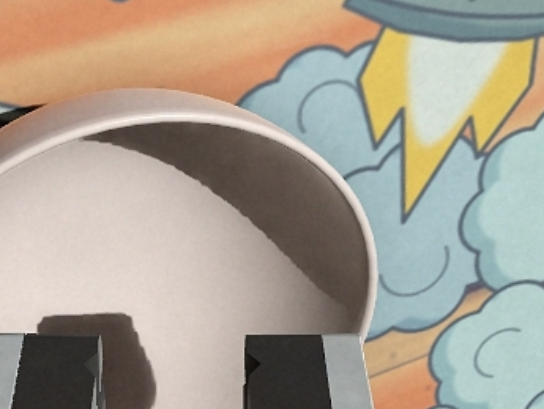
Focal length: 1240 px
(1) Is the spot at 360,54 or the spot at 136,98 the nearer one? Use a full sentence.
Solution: Between the spot at 360,54 and the spot at 136,98, the one closer to the camera is the spot at 136,98.
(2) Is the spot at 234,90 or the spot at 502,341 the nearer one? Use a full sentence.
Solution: Between the spot at 234,90 and the spot at 502,341, the one closer to the camera is the spot at 234,90.
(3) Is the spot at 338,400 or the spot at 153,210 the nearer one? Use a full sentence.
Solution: Between the spot at 338,400 and the spot at 153,210, the one closer to the camera is the spot at 338,400.
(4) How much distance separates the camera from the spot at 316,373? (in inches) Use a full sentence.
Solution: In this image, the depth of the spot at 316,373 is roughly 5.9 inches.
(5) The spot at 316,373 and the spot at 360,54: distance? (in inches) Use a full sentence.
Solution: The Euclidean distance from the spot at 316,373 to the spot at 360,54 measures 2.9 inches.
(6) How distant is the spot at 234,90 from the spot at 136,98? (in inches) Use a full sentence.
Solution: The actual distance between the spot at 136,98 and the spot at 234,90 is close to 1.7 inches.
